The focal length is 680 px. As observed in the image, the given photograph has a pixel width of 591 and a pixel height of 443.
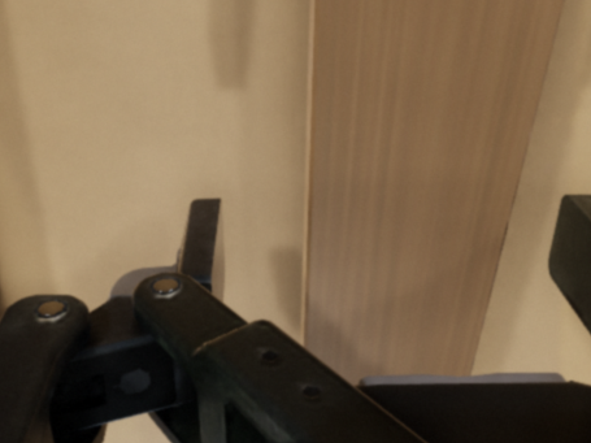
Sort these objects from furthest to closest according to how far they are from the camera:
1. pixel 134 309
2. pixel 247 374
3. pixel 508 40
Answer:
pixel 508 40
pixel 134 309
pixel 247 374

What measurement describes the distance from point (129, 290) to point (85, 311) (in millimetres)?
15

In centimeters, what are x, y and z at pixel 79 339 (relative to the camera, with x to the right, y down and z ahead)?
(-3.4, 1.9, 10.7)

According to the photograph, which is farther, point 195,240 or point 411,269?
point 411,269

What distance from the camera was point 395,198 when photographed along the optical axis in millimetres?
156

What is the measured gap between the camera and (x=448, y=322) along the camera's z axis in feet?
0.592

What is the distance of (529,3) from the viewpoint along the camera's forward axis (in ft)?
0.428

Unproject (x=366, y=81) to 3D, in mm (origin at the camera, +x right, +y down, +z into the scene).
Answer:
(15, -29, 139)

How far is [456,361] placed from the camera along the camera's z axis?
0.189 metres

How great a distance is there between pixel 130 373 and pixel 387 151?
0.072 m

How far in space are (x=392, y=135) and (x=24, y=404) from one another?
0.092 metres

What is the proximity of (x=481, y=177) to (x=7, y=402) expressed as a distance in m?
0.108

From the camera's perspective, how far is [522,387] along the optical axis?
96 millimetres

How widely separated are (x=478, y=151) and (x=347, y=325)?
5.9 centimetres

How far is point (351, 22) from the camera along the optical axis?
131mm

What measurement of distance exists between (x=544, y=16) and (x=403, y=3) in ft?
0.091

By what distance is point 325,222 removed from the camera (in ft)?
0.524

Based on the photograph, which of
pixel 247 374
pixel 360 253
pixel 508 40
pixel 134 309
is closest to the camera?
pixel 247 374

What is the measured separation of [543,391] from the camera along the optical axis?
9.6 centimetres

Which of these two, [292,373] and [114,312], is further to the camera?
[114,312]

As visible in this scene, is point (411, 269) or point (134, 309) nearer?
point (134, 309)

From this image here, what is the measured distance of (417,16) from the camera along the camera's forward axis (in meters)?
0.131

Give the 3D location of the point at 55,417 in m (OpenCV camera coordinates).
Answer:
(-0.040, 0.033, 0.111)
